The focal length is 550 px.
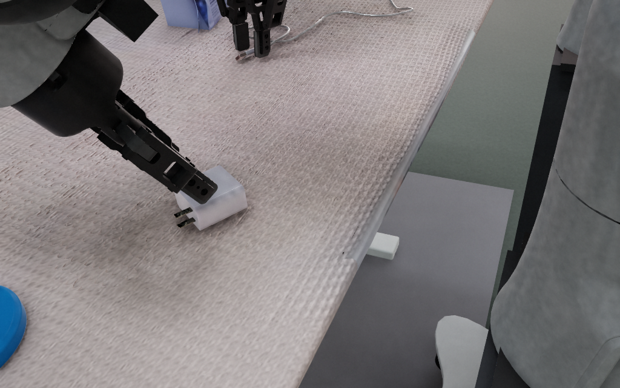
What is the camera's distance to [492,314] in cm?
39.1

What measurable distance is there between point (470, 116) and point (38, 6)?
1942mm

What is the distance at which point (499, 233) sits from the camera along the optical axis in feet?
5.026

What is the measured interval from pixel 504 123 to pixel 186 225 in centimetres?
171.9

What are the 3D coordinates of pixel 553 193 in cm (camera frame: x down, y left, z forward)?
(-0.1, -13.3, 30.0)

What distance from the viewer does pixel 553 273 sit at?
12.18 inches

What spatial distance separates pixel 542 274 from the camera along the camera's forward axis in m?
0.319

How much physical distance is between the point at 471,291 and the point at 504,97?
1.033 meters

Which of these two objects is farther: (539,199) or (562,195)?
(539,199)

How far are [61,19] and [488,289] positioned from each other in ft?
4.090

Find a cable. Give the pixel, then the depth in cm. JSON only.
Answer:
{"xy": [404, 8], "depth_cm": 85.6}

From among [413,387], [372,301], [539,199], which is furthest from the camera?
[372,301]

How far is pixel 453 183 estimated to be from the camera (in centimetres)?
172.2

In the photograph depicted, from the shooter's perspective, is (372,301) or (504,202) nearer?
(372,301)

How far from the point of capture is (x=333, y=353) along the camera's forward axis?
126.3 centimetres

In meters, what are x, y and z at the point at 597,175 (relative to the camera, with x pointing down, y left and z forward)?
(-0.009, -0.136, 0.259)

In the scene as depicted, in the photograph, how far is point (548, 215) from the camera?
30.7 cm

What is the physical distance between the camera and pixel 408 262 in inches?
57.96
